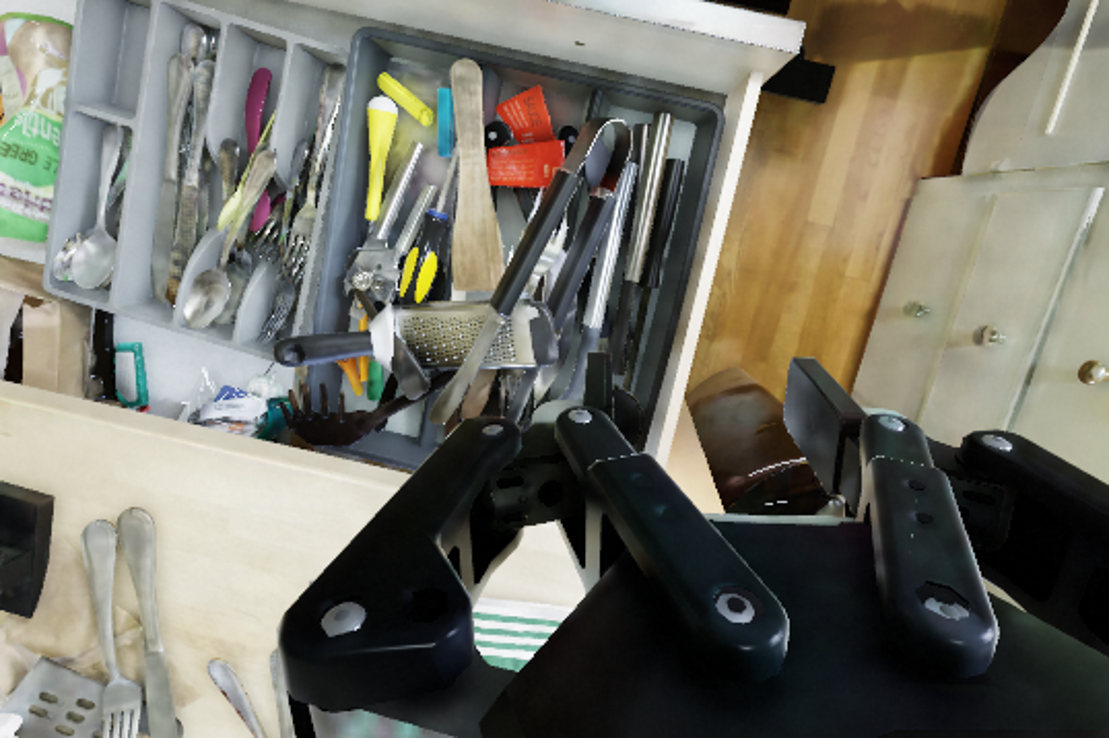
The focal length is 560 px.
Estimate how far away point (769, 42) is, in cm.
38.1
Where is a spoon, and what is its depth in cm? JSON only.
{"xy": [87, 264], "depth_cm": 54.8}
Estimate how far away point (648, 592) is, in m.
0.079
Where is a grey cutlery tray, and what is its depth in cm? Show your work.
Position in the image: (122, 48)
Edges: (171, 331), (215, 10)
Size in the image = √((215 - 171)² + (331 - 10)²) = 324 px
True size ≈ 30.7 cm
Distance from the camera = focal length × true size / size in the image = 560 × 30.7 / 324 = 53.1 cm
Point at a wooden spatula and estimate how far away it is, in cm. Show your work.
Position in the image: (485, 269)
Edges: (478, 63), (478, 290)
Size in the image = 290 - 63 = 227 px
True size ≈ 20.3 cm
Distance from the camera = focal length × true size / size in the image = 560 × 20.3 / 227 = 50.1 cm
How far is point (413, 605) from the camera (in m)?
0.075
